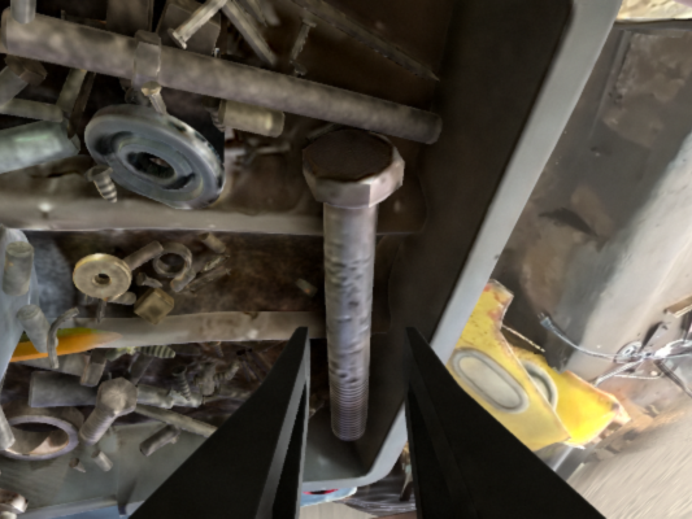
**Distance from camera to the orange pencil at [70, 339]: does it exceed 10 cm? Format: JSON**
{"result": true}

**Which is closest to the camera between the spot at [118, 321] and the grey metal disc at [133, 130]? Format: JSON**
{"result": "grey metal disc at [133, 130]"}

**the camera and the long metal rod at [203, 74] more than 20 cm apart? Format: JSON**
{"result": false}

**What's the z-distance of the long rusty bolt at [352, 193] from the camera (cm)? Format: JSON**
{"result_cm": 12.7}

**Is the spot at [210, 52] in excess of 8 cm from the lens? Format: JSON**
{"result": true}

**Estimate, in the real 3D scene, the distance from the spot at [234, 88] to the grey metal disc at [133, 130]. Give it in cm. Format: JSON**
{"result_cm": 2.5}

